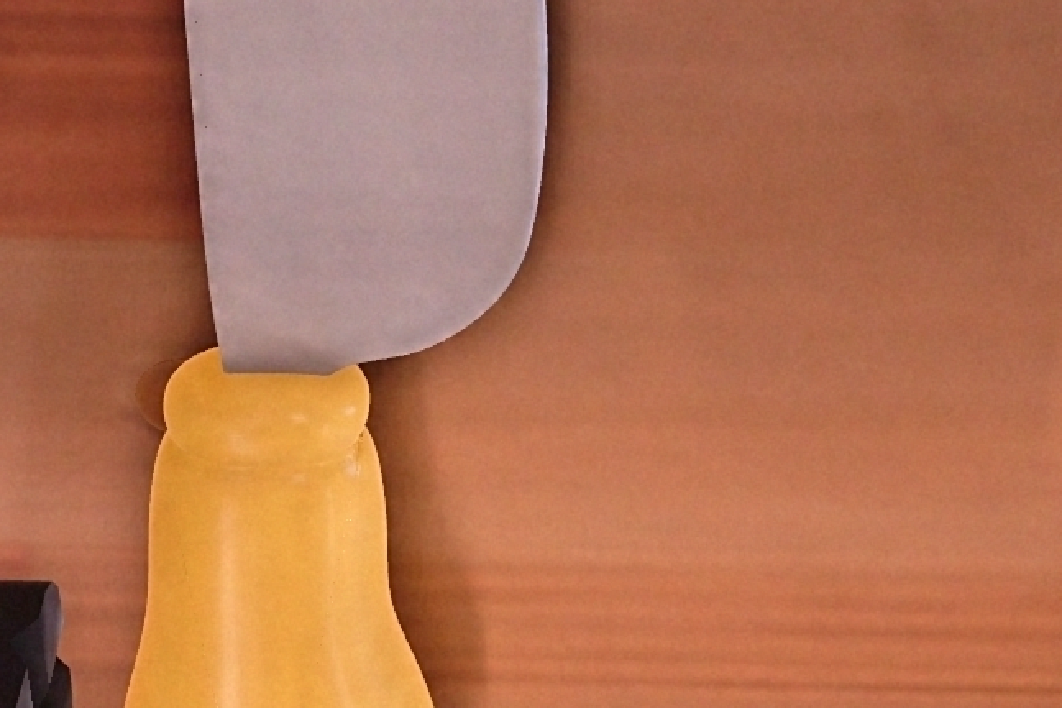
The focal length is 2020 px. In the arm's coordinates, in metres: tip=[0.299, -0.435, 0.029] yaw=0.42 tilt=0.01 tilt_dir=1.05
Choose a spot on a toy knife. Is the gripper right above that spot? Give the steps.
Toy knife: pixel (317, 168)
Where the gripper would land: (581, 477)
Error right in the picture ≈ -0.020 m
Error up in the picture ≈ 0.034 m
Picture right, in the arm's axes = (cos(yaw), sin(yaw)) = (cos(0.42), sin(0.42)) = (0.913, 0.408)
Picture up, in the arm's axes = (-sin(yaw), cos(yaw)) = (-0.408, 0.913)
Move = error right × picture right + error up × picture up = -0.020 × (0.913, 0.408) + 0.034 × (-0.408, 0.913) = (-0.032, 0.023) m
Goal = tip + move = (0.299, -0.435) + (-0.032, 0.023) = (0.267, -0.412) m
Distance to move = √((-0.032)² + 0.023²) = 0.039 m
Lined up (within 0.02 m)? 0.039 ≥ 0.02, so no
